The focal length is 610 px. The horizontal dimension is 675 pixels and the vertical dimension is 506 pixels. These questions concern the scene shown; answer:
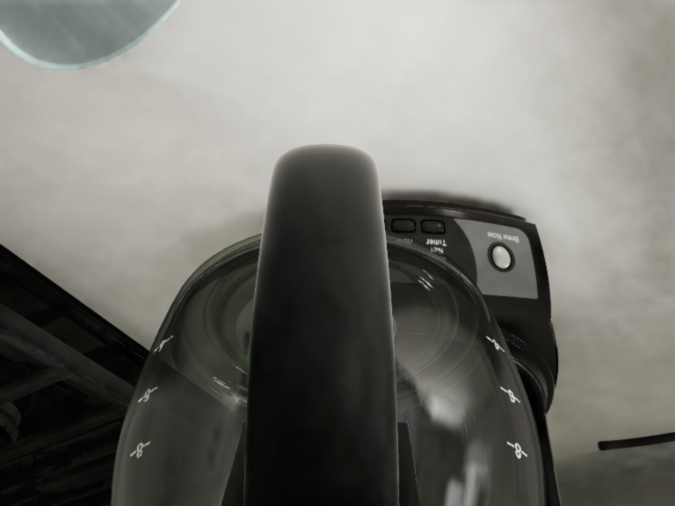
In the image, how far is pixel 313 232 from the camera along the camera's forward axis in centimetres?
13.3

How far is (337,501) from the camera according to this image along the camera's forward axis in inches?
4.22

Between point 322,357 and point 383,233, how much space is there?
0.038 metres

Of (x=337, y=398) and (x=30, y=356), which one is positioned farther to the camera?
(x=30, y=356)

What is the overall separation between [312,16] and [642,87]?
0.477 ft

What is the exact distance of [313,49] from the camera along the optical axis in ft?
0.823

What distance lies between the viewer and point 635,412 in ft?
1.502

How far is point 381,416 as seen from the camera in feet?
0.369

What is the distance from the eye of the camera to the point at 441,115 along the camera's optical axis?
0.897 ft

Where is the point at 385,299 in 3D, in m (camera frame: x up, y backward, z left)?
(-0.010, -0.125, -0.010)

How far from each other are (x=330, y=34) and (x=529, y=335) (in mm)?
177

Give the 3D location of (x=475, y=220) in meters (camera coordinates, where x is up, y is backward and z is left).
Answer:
(0.016, -0.297, -0.067)

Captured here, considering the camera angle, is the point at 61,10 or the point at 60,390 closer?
the point at 61,10

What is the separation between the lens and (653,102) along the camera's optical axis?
0.269 meters

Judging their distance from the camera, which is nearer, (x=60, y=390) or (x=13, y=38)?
(x=13, y=38)

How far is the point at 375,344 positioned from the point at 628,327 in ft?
1.052

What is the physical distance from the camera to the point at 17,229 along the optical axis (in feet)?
1.057

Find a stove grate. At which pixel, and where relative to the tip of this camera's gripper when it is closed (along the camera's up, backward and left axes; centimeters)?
(32, 347), offset (-0.4, -19.3, 16.8)
